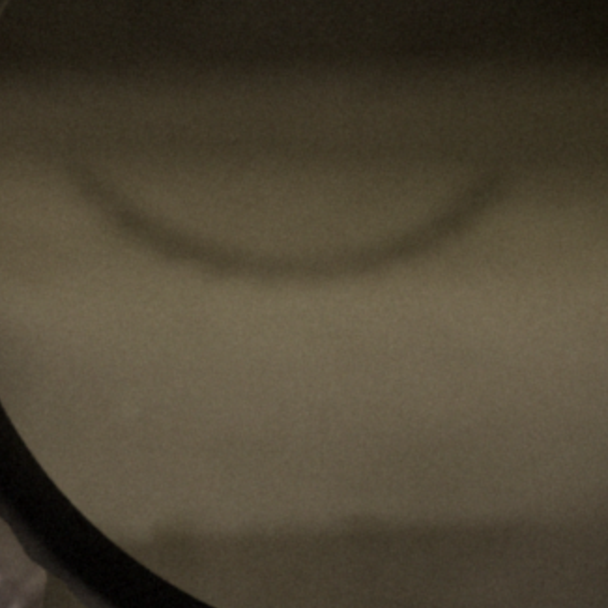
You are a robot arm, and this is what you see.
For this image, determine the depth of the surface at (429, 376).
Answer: 166 millimetres
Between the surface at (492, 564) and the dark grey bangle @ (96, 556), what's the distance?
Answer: 92 millimetres
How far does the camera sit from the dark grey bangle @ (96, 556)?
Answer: 94 millimetres
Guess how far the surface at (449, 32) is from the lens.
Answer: 150 millimetres
